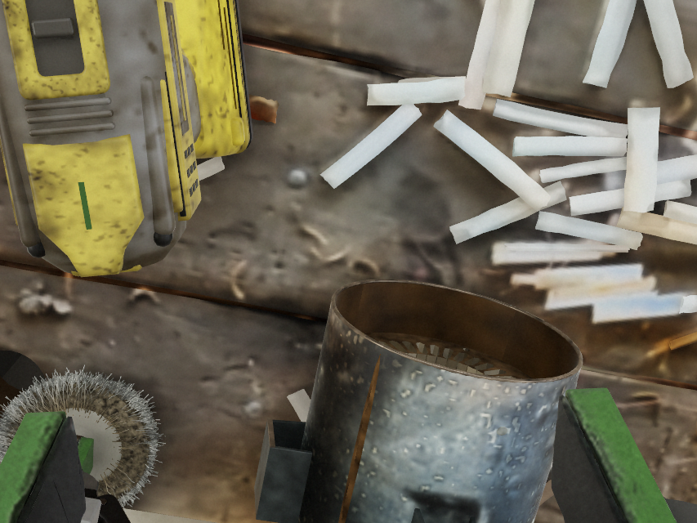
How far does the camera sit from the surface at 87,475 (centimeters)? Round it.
45 centimeters

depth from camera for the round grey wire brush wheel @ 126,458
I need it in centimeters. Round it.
49 centimeters

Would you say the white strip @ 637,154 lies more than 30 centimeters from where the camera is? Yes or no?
yes

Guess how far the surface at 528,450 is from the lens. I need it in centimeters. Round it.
38 centimeters

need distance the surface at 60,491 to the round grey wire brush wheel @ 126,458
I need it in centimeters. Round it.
38 centimeters

